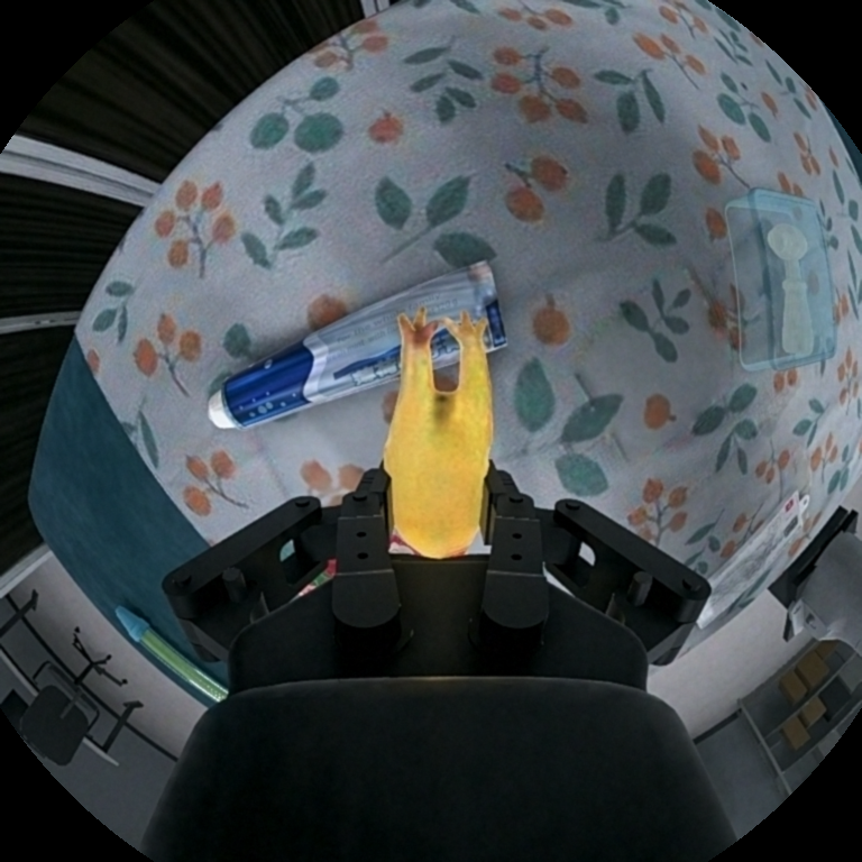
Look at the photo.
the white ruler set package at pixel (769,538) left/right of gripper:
right
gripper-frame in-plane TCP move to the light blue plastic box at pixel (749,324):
235 millimeters right; 91 millimeters up
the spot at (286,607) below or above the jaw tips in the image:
below
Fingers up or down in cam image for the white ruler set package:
down
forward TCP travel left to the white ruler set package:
64 millimeters
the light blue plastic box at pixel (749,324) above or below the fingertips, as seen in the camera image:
above
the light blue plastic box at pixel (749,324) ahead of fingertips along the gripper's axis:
57 millimeters
